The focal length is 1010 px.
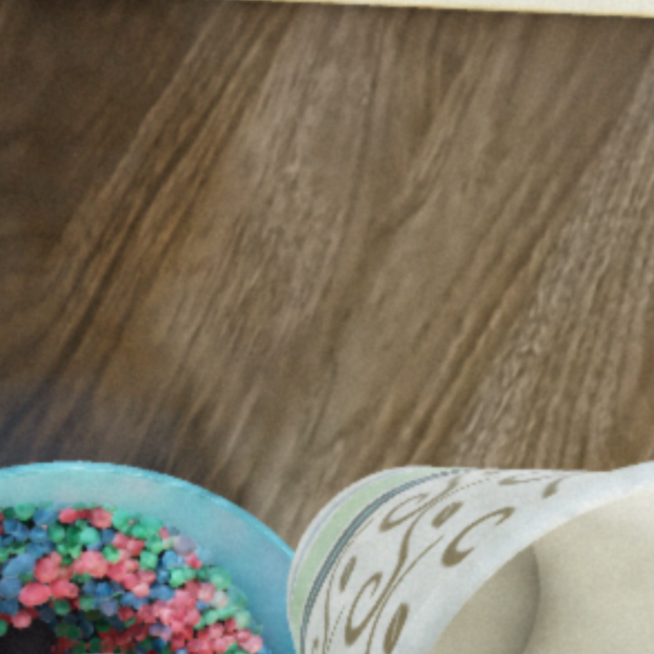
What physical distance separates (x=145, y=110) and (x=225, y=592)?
0.514 ft

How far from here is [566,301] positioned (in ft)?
1.26

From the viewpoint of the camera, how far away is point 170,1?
0.33 m

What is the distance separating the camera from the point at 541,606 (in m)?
0.23

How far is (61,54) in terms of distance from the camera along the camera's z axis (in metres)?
0.32

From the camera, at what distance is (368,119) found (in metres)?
0.36

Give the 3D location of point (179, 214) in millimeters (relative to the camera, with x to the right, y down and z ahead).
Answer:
(-49, -36, 335)

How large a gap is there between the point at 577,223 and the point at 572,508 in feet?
0.92

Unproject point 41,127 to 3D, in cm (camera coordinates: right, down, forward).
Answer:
(-8.9, -6.2, 32.0)

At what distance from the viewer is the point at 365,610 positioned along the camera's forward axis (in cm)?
14.5

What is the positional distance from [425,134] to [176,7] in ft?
0.31

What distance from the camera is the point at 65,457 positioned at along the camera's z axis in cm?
32.4

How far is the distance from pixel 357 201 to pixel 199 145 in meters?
0.06

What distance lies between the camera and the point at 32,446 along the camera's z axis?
321 millimetres

